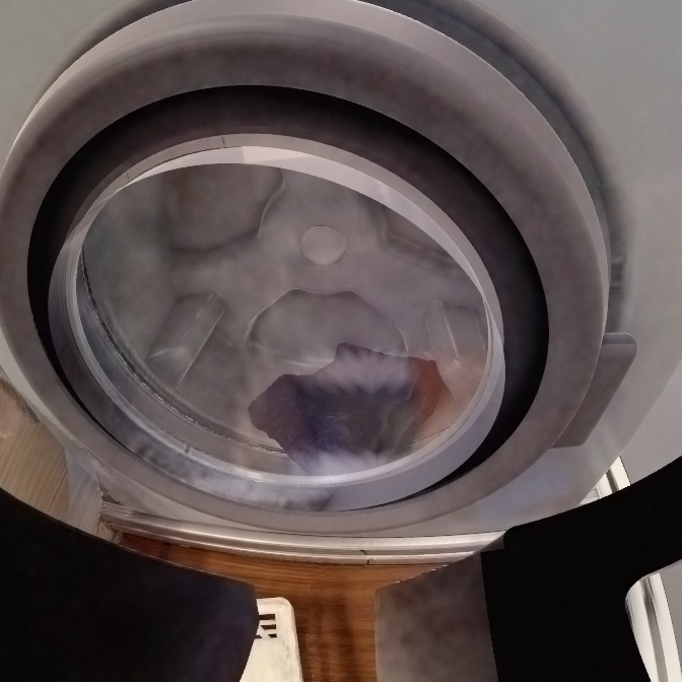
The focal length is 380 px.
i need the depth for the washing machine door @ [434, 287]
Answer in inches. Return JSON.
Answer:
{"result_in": 4.4}
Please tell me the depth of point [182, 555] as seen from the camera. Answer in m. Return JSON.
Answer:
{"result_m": 0.281}
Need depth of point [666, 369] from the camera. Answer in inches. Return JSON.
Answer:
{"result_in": 5.1}
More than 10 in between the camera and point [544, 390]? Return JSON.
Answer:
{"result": false}
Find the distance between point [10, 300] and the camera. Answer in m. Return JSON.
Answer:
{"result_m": 0.105}
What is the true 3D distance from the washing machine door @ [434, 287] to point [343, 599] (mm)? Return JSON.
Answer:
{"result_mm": 259}
